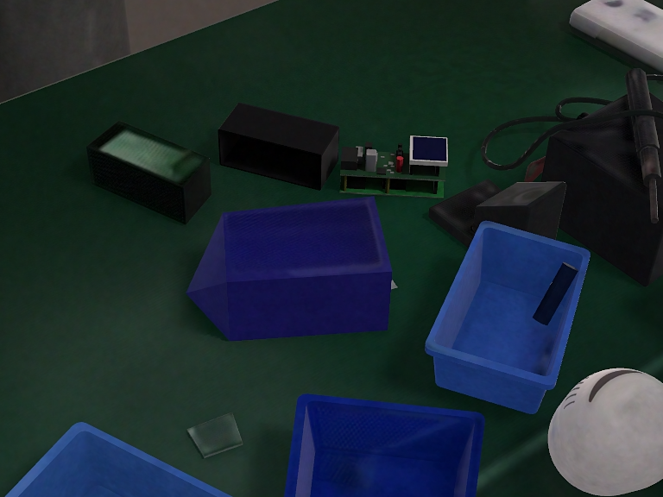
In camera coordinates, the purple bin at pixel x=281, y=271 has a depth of 32.7 inches.
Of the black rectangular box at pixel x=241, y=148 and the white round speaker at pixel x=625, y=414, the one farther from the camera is the black rectangular box.
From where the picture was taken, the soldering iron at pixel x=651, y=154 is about 34.8 inches away.
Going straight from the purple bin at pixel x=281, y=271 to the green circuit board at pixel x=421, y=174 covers 8.0 inches.
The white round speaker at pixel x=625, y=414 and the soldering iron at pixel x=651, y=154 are 10.0 inches apart.
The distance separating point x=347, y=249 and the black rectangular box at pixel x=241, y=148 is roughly 8.8 inches.
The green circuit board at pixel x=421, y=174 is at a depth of 38.6 inches.
